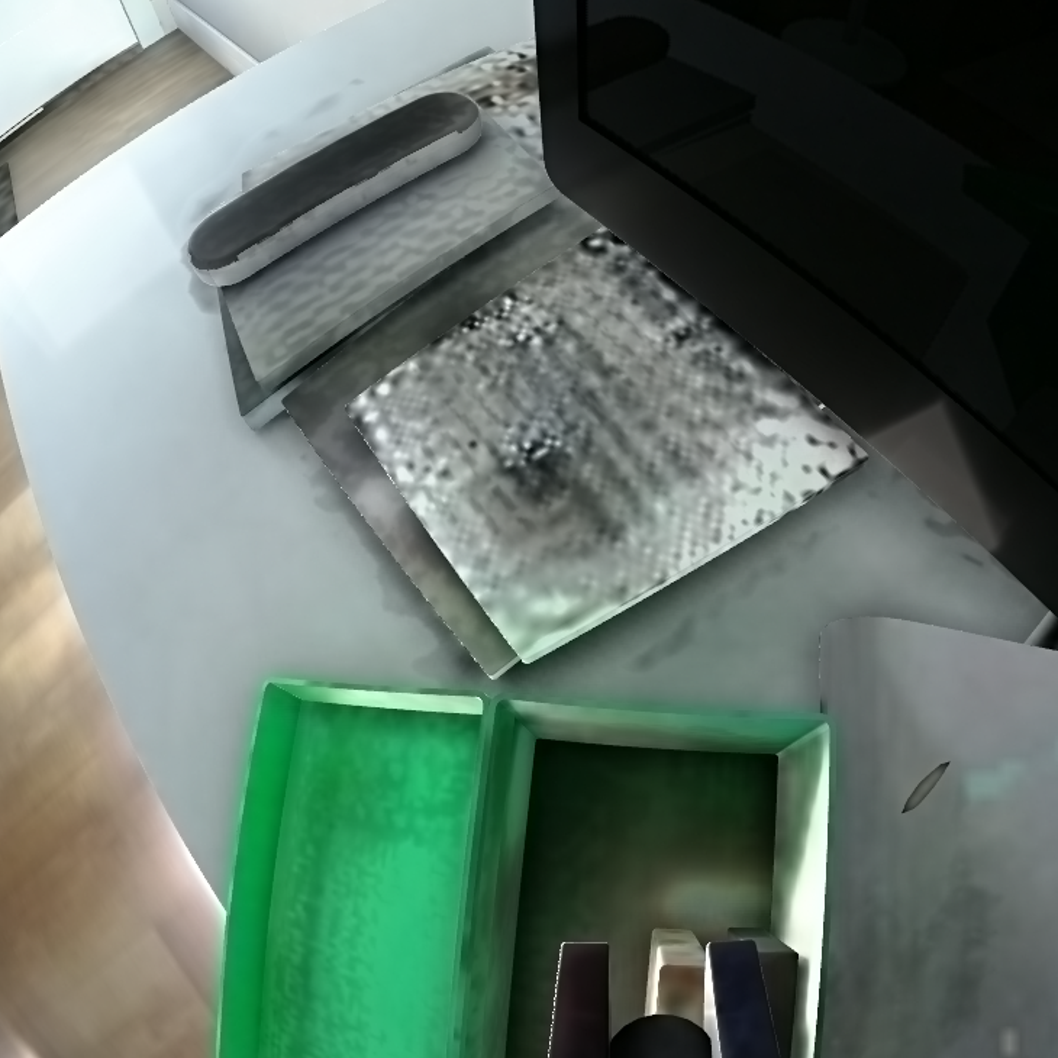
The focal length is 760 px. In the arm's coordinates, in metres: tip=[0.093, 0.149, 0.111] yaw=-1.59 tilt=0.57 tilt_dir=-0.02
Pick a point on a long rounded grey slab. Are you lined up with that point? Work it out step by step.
Long rounded grey slab: pixel (350, 177)
Where the gripper would land: (649, 916)
Gap right in the picture ≈ -0.119 m
Gap up in the picture ≈ 0.259 m
Picture right, in the arm's axes = (cos(yaw), sin(yaw)) = (cos(-1.59), sin(-1.59)) = (-0.019, -1.000)
Picture up, in the arm's axes = (-sin(yaw), cos(yaw)) = (1.000, -0.019)
Move = gap right * picture right + gap up * picture up = -0.119 * (-0.019, -1.000) + 0.259 * (1.000, -0.019) = (0.261, 0.114) m
New position = tip + move = (0.093, 0.149) + (0.261, 0.114) = (0.354, 0.263) m
Distance to move = sqrt(0.261^2 + 0.114^2) = 0.285 m
Lined up (within 0.02 m)? 0.285 >= 0.02, so no
